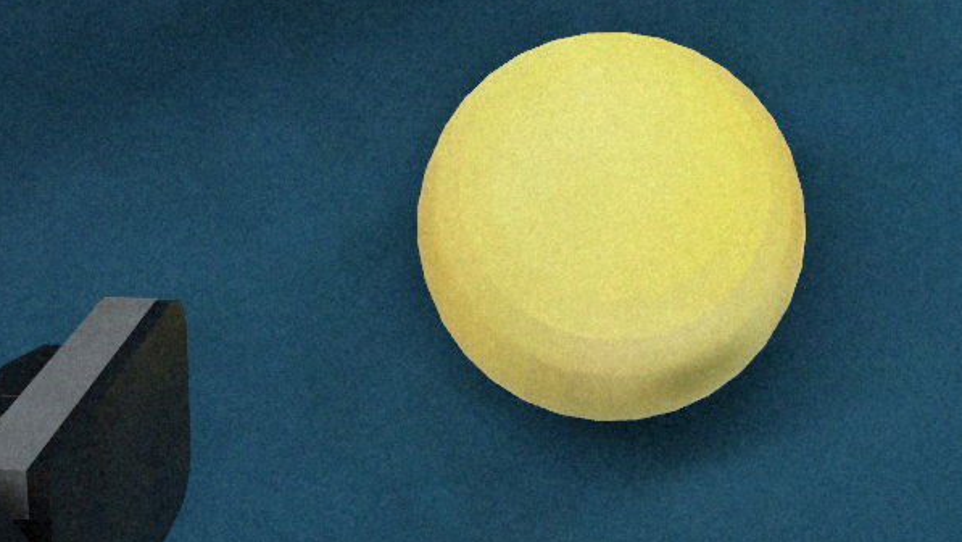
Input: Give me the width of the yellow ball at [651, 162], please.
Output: 4.9 cm
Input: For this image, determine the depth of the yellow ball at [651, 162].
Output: 18.1 cm
